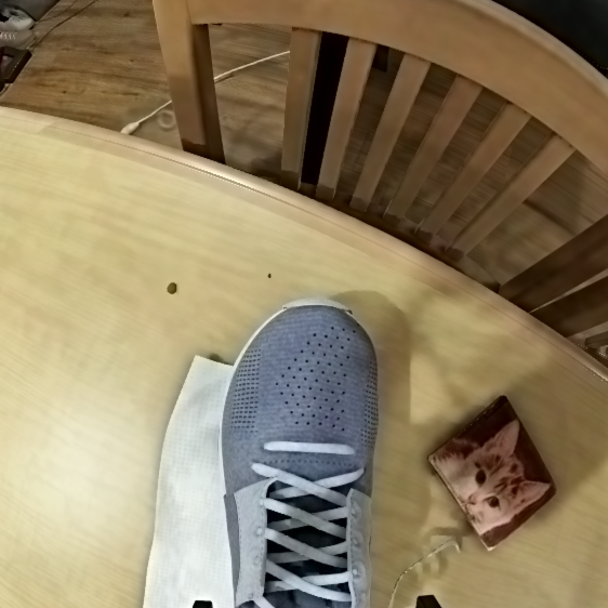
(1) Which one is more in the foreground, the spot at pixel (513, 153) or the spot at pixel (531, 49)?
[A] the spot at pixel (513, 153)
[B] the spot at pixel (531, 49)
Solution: [B] the spot at pixel (531, 49)
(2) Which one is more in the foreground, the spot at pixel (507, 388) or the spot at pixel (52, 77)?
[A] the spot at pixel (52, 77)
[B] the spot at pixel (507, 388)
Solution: [B] the spot at pixel (507, 388)
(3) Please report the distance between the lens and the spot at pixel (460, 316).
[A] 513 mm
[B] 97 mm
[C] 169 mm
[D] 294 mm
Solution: [D] 294 mm
